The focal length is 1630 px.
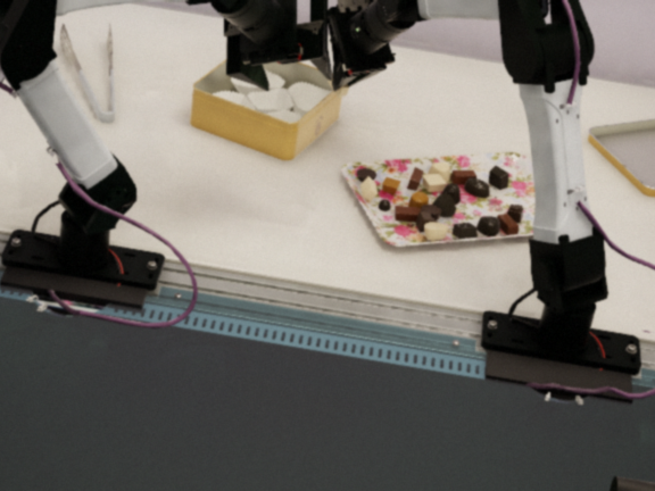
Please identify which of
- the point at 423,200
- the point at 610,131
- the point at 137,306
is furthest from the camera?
the point at 610,131

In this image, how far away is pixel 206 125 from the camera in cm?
237.9

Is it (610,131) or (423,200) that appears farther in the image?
(610,131)

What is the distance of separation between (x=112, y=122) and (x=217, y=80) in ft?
0.583

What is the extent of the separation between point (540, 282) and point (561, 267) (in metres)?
0.033

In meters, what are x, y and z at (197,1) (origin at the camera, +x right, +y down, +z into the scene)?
(-0.152, -0.285, 1.902)

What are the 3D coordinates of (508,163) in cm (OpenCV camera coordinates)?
(26.8, -12.2, 241.2)

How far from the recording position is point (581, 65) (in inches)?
76.28

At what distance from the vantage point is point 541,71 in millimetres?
1914

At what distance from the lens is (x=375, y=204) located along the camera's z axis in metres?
2.276

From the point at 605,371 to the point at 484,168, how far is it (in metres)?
0.471

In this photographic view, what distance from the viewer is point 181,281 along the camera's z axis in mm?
2079

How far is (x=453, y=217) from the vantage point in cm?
227.2

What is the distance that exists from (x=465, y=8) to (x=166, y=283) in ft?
1.684

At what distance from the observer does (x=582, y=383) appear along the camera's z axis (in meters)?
1.996

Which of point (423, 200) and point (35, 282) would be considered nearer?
point (35, 282)

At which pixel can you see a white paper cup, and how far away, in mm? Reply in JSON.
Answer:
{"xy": [274, 96], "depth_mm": 2444}

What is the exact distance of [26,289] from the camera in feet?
6.616
